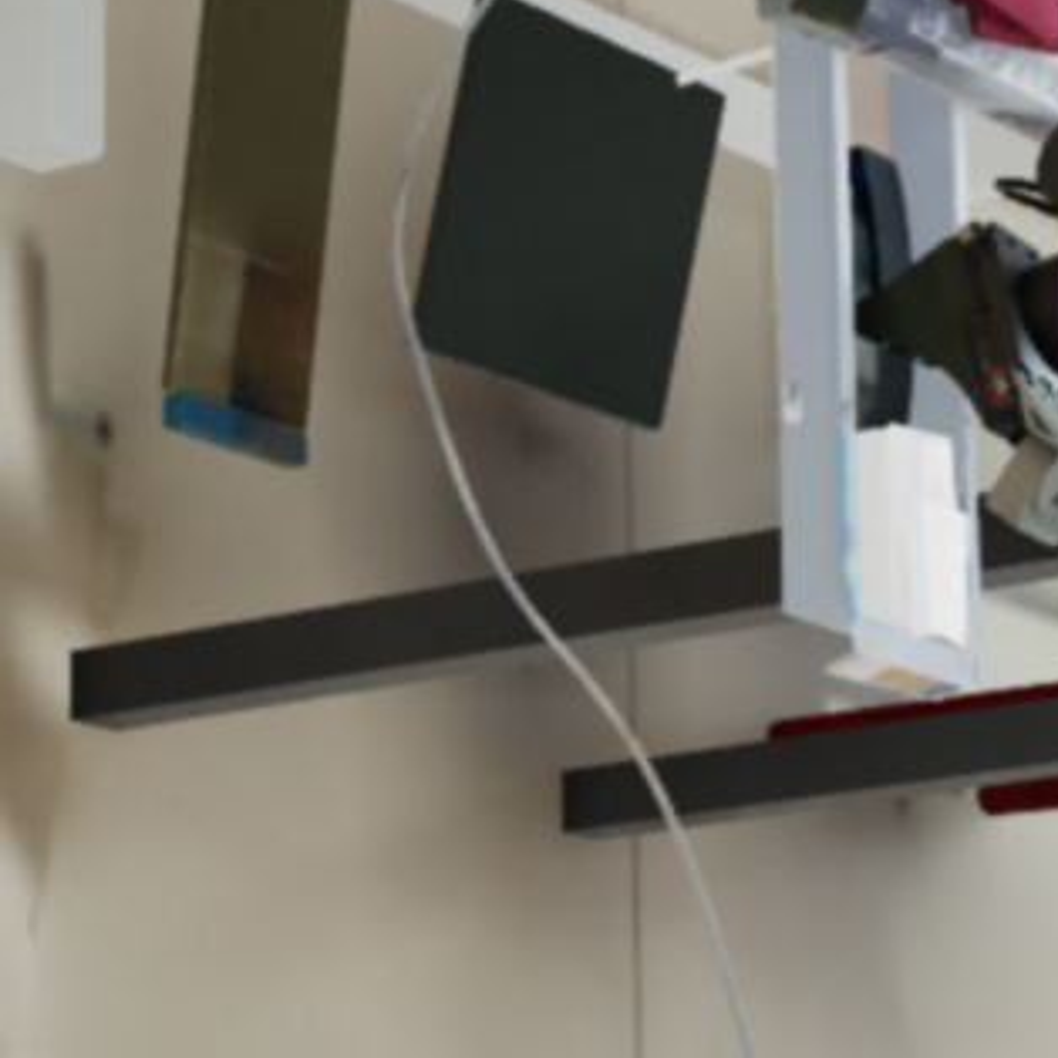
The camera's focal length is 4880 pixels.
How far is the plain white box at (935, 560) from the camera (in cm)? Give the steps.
Physical span ~ 7.0 cm
Opposite edges: (935, 498), (935, 636)
Span in pixels = 636 - 498 = 138 px
Distance from the camera = focal length * physical span / span in pixels = 4880 * 7.0 / 138 = 247.5 cm
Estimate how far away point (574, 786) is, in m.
3.288
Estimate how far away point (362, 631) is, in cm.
276.7
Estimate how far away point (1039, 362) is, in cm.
231.0
